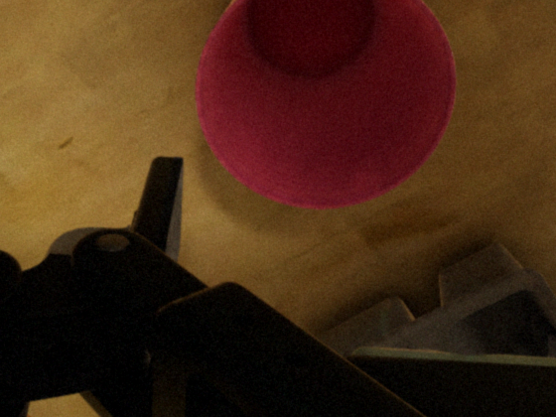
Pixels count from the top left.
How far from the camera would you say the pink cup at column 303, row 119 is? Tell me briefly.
It's roughly 281 millimeters from the lens.
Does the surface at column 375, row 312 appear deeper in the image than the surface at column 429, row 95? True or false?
true
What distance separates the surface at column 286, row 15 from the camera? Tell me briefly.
About 292 millimeters from the camera.
